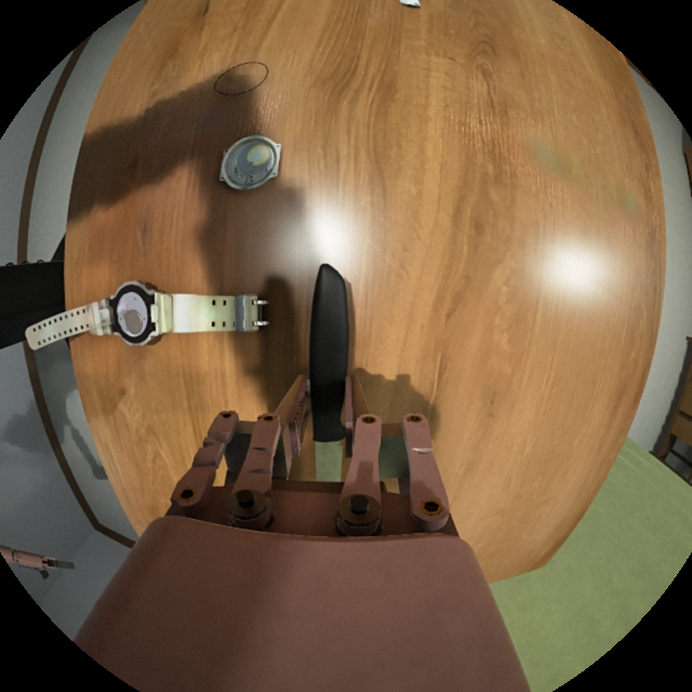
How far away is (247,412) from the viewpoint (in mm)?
209

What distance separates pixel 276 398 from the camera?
20.6 cm

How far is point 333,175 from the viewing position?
16.5 cm

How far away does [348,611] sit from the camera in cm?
3.0

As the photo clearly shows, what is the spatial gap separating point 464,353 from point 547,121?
0.765ft

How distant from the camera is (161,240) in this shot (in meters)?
0.173

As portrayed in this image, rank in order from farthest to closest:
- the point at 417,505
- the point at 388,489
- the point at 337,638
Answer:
the point at 388,489, the point at 417,505, the point at 337,638

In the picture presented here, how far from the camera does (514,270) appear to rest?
180mm

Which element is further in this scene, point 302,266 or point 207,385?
point 207,385

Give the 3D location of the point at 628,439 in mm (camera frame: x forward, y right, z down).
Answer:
(658, 1149, 380)

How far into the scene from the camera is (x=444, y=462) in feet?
0.730

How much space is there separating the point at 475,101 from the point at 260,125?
171 millimetres

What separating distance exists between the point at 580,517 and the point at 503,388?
342 millimetres

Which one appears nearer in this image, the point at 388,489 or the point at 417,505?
the point at 417,505

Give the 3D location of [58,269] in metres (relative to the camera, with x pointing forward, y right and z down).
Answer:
(0.410, -0.724, -0.192)

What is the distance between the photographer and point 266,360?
0.649ft

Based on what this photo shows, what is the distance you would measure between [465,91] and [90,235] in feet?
1.160

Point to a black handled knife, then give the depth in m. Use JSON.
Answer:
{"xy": [328, 377], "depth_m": 0.163}

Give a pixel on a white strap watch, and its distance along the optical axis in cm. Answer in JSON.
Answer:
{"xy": [141, 322], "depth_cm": 17.3}
